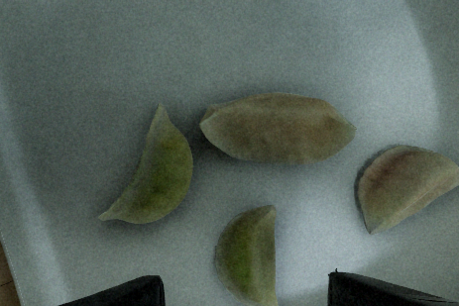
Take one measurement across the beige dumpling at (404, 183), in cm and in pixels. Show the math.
Actual size ≈ 3.1 cm
Edge pixels: (383, 152), (421, 209)
Size in pixels = √((421 − 383)² + (209 − 152)²) = 69 px
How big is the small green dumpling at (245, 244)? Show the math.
Actual size ≈ 4.4 cm
Edge pixels: (245, 211), (247, 305)
Size in pixels = √((247 − 245)² + (305 − 211)²) = 94 px
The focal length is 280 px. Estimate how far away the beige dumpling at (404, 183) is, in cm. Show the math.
Depth = focal length × actual size / size in pixels = 280 × 3.1 / 69 = 12.6 cm
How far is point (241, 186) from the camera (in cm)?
13.5
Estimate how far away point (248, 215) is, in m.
0.132
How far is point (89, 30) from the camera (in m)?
0.138
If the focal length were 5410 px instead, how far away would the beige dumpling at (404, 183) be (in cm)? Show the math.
Depth = focal length × actual size / size in pixels = 5410 × 3.1 / 69 = 243.1 cm
